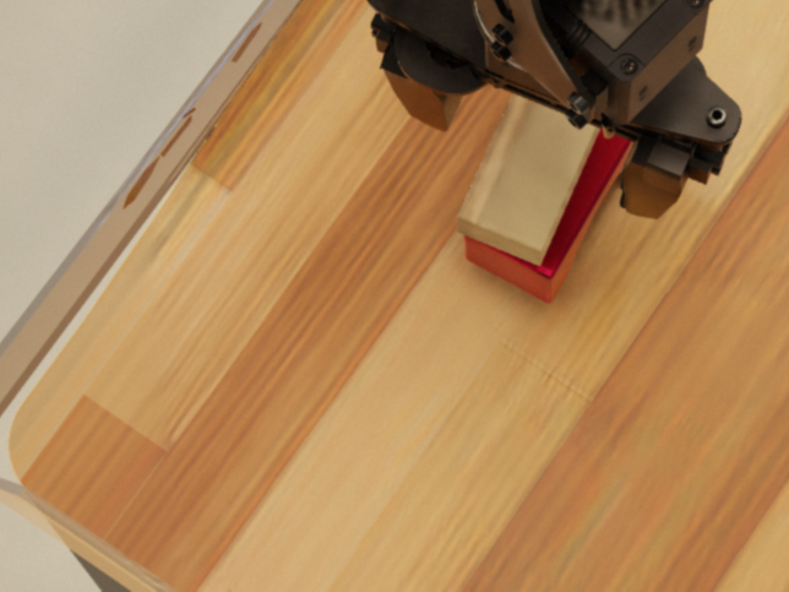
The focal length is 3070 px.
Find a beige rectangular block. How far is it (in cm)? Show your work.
Pixel: (531, 157)
Edge pixels: (482, 160), (569, 198)
Size in the image = √((569 - 482)² + (198 - 160)²) = 95 px
True size ≈ 2.6 cm
Depth = focal length × true size / size in the image = 3070 × 2.6 / 95 = 84.0 cm
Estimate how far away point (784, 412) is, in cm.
87.3
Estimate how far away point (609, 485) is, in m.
0.867
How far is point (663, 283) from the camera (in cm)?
88.5
